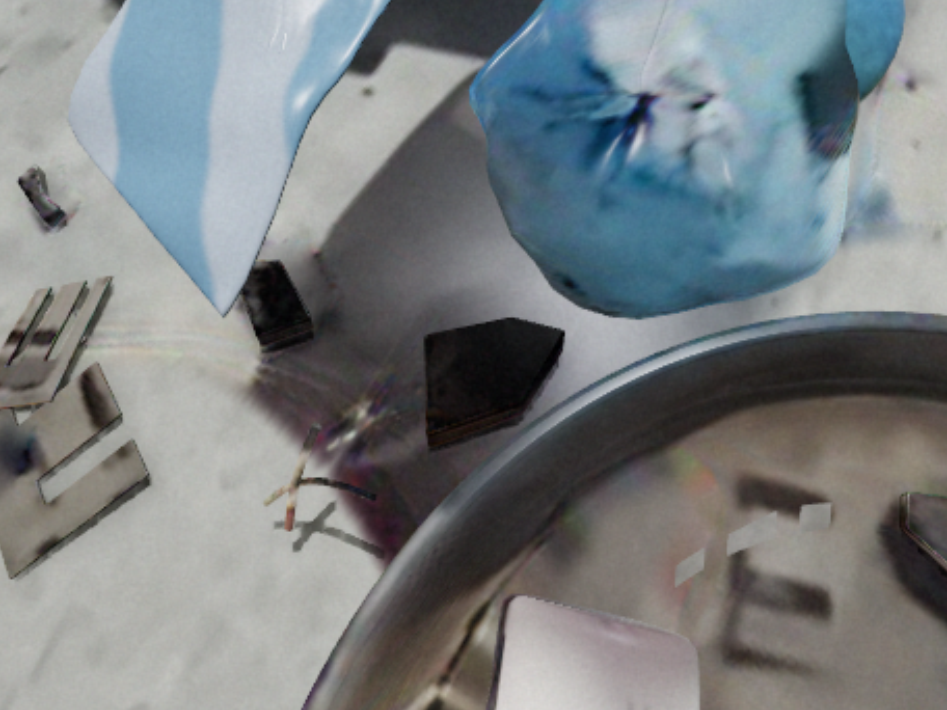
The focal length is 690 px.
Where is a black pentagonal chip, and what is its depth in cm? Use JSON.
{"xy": [464, 399], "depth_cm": 16.0}
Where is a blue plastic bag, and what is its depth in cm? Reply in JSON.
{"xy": [651, 177], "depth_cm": 14.8}
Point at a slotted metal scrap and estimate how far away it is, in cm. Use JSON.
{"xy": [23, 453], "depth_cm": 16.2}
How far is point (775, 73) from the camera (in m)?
0.16
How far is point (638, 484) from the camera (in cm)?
15.5
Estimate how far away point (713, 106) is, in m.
0.15
